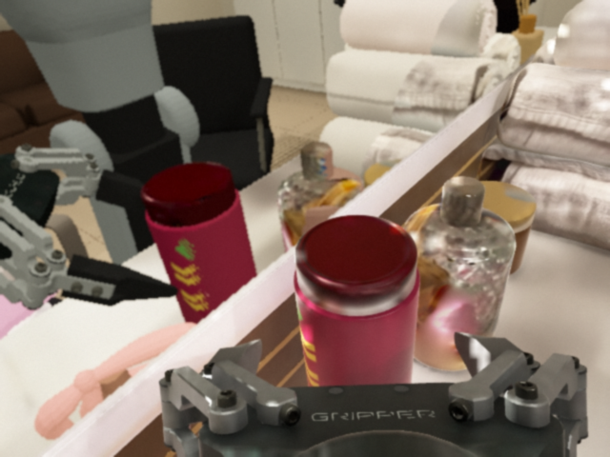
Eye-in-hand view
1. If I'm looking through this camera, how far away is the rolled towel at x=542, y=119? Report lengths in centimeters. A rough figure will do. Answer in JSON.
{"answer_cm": 47}
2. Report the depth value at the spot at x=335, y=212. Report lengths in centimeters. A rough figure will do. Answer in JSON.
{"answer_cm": 31}
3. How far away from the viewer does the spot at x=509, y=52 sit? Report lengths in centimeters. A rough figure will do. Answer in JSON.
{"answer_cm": 50}
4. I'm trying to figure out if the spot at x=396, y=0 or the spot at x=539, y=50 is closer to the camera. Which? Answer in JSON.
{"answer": "spot at x=396, y=0"}
